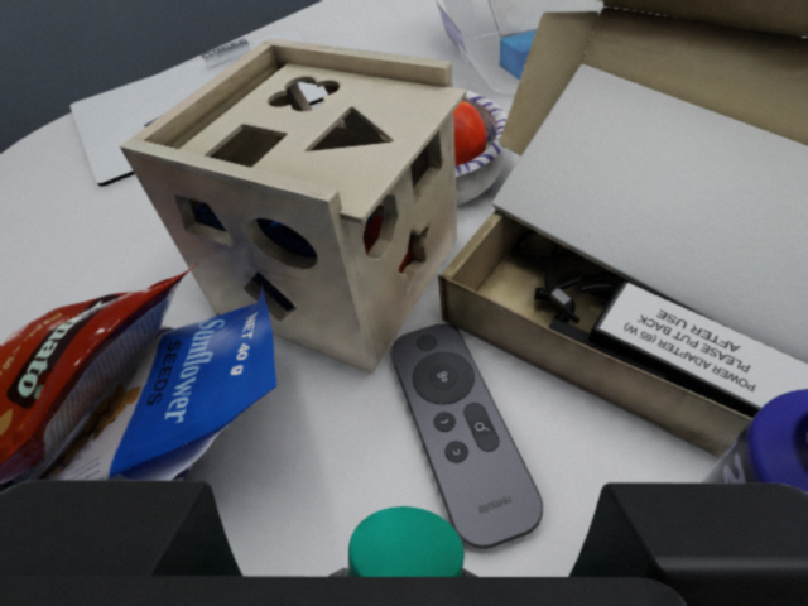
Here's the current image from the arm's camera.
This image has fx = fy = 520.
What is the separation between the fingertips and the wooden shape sorter cube seen at (234,128)? Write numbers in words.
Twenty-six centimetres

If I wanted my jaws lined up with the red snack bag seen at (51,398), how far would I slide sideways? Write numbers in words.
Fifteen centimetres left

How far away along the pointing direction is the red snack bag seen at (51,398) from the gripper fingertips? Write numbers in words.
Nine centimetres

Check whether the dark grey remote seen at (486,501) sits less than 6 centimetres away from the jaw tips.
No

